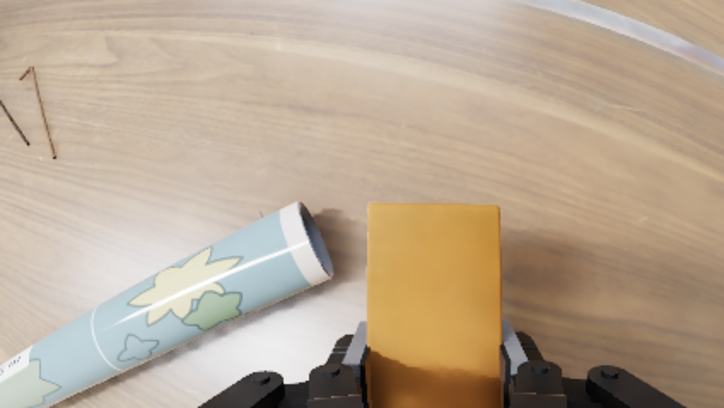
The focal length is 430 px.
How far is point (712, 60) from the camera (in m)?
0.248
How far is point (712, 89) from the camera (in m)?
0.245
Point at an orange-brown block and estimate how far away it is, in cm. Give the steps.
Pixel: (458, 343)
Edge pixels: (367, 323), (501, 323)
Apparent span = 501 - 367 = 134 px
True span ~ 4.1 cm
Depth = focal length * true span / apparent span = 430 * 4.1 / 134 = 13.2 cm
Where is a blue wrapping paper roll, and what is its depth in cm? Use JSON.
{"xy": [186, 311], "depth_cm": 19.2}
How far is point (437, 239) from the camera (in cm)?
13.3
